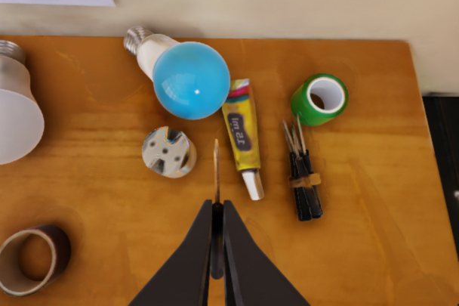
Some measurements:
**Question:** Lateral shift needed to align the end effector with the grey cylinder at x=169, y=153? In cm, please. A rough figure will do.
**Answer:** Left: 3 centimeters.

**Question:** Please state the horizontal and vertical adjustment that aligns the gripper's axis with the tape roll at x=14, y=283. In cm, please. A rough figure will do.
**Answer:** Left: 14 centimeters, then down: 9 centimeters.

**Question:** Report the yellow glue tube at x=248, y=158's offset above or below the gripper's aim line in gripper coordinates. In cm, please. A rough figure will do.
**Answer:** Down: 2 centimeters.

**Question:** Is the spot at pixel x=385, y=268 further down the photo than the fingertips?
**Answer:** Yes.

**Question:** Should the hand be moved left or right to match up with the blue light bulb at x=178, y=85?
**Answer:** Left.

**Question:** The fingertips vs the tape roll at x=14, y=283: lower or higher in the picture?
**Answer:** Higher.

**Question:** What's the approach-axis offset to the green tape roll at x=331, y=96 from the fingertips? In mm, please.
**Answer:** 109 millimeters.

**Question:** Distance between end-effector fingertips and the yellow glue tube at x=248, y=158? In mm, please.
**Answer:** 80 millimeters.

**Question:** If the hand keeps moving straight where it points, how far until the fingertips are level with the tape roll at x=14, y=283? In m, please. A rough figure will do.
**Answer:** 0.02 meters.

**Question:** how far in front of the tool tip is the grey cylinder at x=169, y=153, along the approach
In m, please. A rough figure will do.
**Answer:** 0.05 meters.

